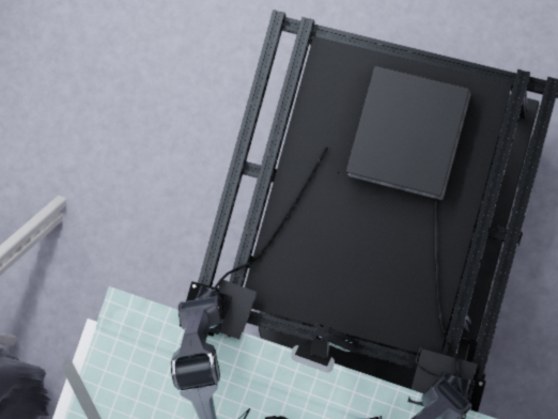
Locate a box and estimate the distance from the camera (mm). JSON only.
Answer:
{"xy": [401, 154], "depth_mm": 4489}

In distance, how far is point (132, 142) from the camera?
538.7 centimetres

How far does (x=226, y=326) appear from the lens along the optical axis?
4513 millimetres

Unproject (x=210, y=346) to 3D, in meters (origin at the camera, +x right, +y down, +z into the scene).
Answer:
(-0.148, 0.294, 4.155)

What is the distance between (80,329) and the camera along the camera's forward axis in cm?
534.5

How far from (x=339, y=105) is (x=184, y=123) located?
0.88 meters

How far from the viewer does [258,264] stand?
15.013 feet

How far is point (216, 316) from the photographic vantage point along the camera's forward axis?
4348 millimetres

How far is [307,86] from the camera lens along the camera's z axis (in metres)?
4.61

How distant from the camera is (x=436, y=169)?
4.47 meters

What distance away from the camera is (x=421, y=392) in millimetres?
4445

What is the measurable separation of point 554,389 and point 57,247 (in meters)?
1.42

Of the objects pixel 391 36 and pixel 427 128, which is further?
pixel 391 36

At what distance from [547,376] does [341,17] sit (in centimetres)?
113.2

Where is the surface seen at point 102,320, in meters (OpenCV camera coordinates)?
(-0.416, 0.260, 4.561)

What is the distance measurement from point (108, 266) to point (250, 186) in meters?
0.45

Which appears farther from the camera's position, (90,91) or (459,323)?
(90,91)
